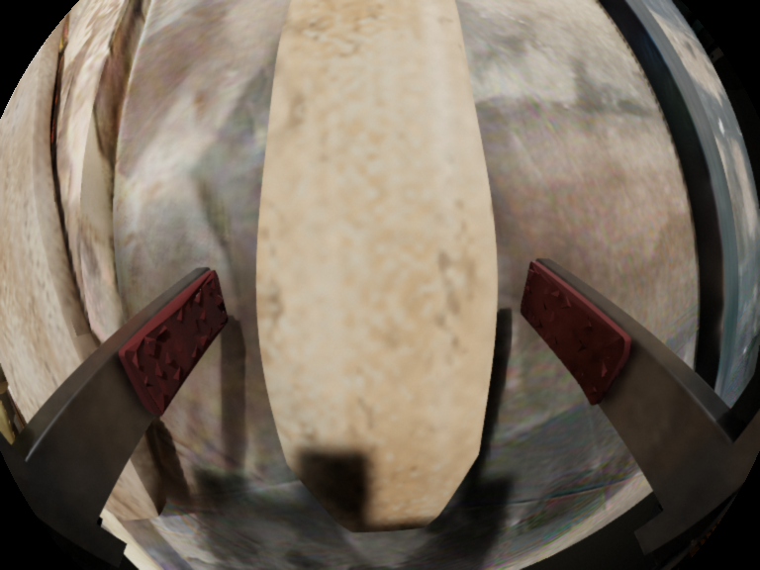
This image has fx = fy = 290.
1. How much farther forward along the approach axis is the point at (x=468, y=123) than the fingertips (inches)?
About 0.5 in.
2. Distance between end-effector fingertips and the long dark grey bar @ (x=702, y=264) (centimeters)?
About 19.7 cm.
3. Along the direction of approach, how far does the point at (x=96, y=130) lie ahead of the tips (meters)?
About 0.029 m.
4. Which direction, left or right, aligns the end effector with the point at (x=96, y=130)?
Left.
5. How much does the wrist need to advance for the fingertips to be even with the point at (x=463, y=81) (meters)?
About 0.017 m.
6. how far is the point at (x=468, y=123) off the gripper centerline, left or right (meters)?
Right 0.027 m.
